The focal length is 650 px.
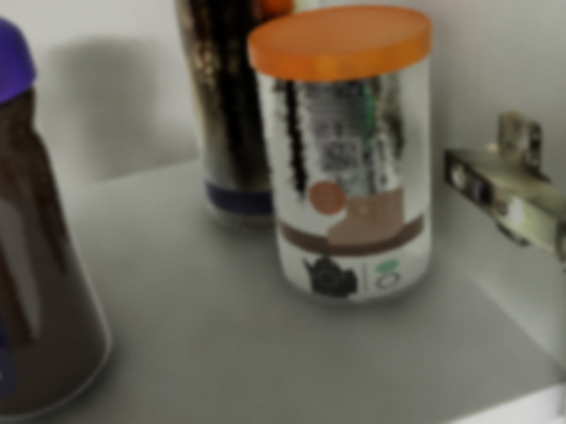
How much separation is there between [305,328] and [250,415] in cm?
5.0

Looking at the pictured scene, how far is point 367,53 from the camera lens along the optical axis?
0.767ft

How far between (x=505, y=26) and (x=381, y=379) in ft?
0.453

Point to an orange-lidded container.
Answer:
(356,129)

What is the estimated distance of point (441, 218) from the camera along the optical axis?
315 mm

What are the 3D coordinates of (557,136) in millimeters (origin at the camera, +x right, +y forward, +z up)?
(91, 216, 25)

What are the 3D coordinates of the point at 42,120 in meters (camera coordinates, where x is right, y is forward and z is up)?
(-0.150, 0.401, 0.057)

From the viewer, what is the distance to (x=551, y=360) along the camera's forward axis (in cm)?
25.4

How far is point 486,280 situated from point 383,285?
4.5 cm

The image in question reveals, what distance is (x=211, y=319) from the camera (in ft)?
0.972

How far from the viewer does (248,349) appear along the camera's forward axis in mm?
277

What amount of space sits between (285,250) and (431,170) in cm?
8.0

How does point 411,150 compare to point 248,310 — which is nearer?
point 411,150

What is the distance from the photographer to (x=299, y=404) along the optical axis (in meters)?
0.249

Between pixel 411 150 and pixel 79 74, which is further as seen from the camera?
pixel 79 74

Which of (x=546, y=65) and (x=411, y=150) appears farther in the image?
(x=411, y=150)

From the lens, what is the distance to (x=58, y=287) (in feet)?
0.801

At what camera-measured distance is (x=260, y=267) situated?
0.328 meters
